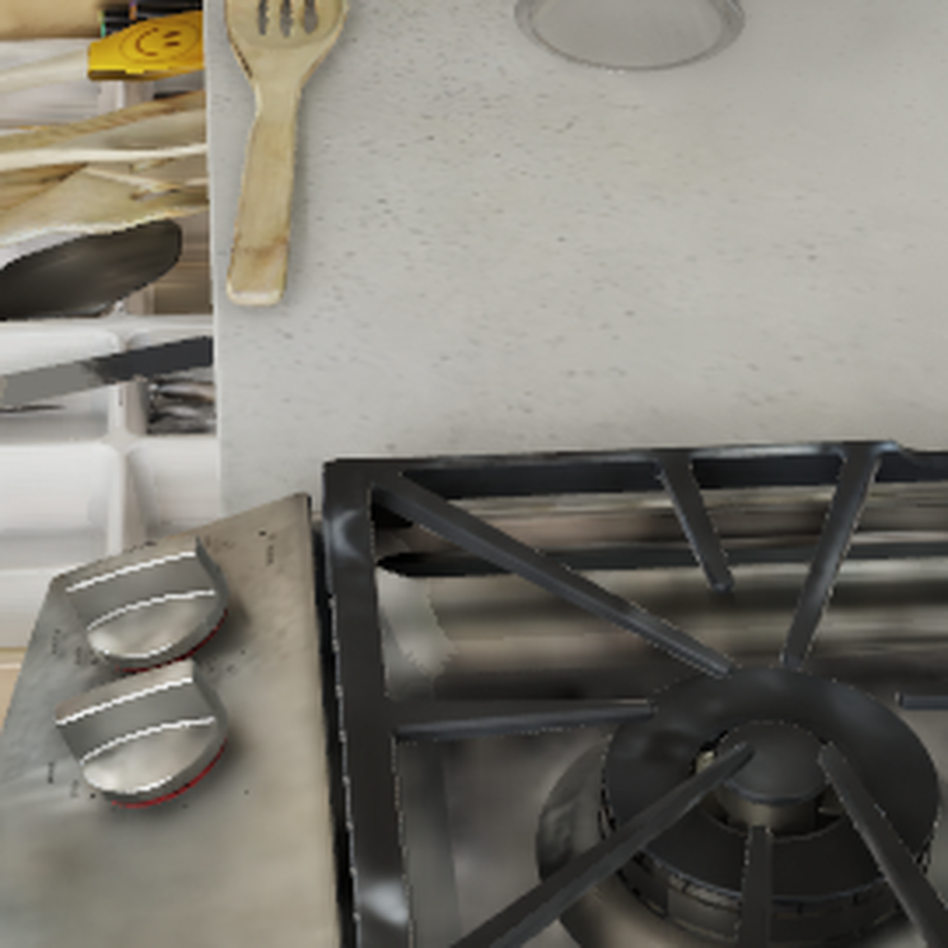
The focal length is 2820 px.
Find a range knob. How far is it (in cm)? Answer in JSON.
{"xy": [159, 585], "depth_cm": 100.4}
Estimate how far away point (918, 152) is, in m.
1.297
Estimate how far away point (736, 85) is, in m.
1.342
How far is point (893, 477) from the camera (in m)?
1.066
